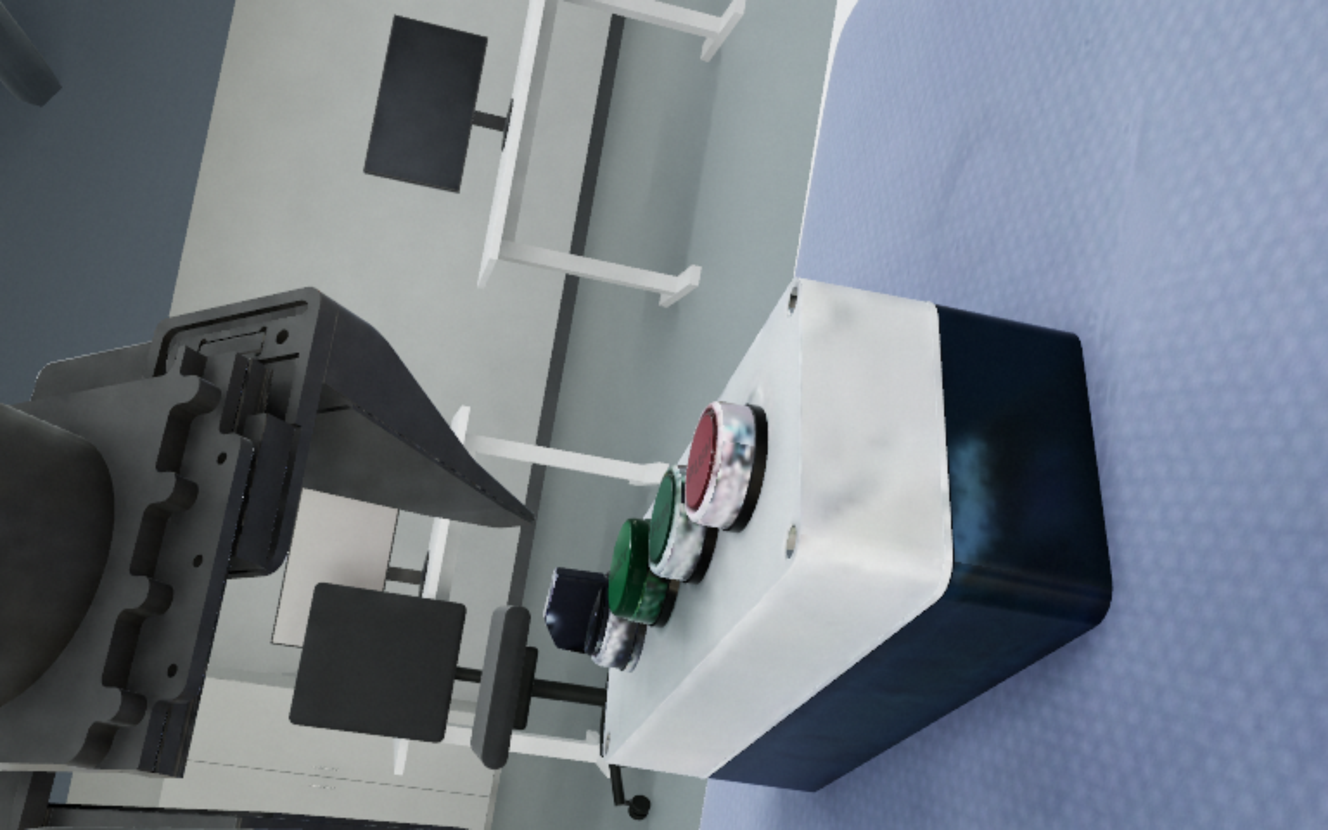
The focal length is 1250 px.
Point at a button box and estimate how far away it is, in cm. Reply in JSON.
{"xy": [912, 459], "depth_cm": 25.5}
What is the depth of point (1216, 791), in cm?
21.3
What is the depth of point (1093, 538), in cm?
25.8
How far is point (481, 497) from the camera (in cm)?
30.0
